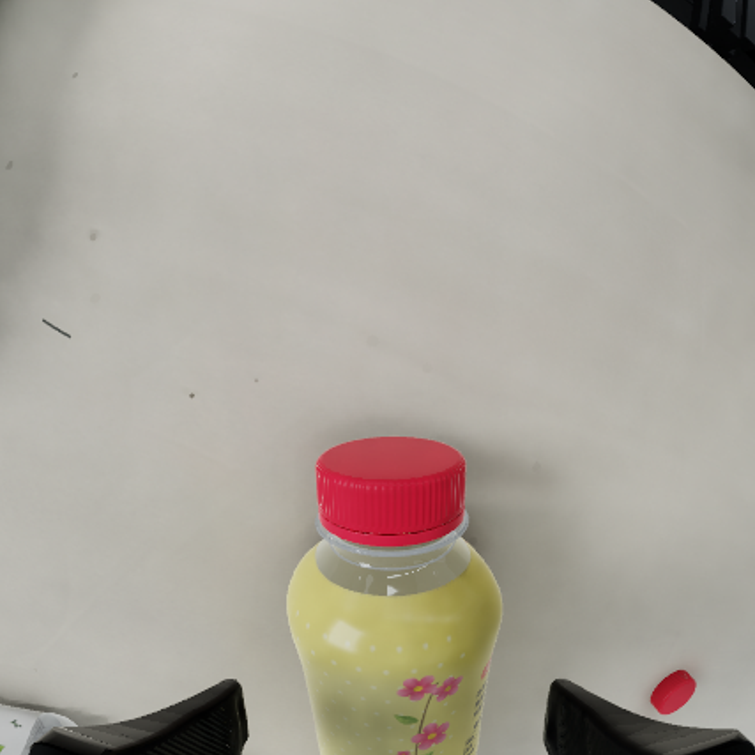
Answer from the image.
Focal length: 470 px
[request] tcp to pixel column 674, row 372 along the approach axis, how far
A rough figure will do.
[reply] 0.04 metres
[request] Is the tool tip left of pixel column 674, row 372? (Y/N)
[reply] Y
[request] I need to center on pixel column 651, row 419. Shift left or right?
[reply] Right
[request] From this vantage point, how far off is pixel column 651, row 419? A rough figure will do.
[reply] 0.17 metres
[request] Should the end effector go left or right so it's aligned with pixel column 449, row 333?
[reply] Right
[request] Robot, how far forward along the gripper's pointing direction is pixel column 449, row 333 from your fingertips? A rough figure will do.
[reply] 0.02 metres
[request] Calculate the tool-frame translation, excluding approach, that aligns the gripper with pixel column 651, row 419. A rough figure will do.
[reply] 0.10 metres right; 0.09 metres up
